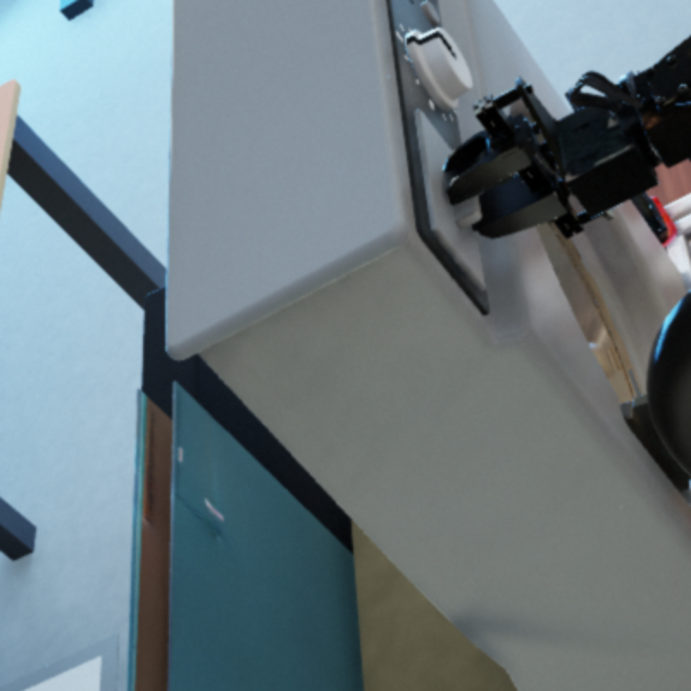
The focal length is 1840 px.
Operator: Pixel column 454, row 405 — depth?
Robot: 38.1 inches
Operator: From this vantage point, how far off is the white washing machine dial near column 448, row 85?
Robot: 40.7 inches
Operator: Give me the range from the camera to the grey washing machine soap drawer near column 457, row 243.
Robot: 36.6 inches
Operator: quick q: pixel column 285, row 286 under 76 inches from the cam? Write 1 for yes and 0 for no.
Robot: 1
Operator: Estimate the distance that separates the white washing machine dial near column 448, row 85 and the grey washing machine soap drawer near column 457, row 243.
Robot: 5.5 inches
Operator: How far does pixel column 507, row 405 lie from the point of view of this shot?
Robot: 38.2 inches
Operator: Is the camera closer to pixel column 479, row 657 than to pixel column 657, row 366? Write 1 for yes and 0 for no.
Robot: 0
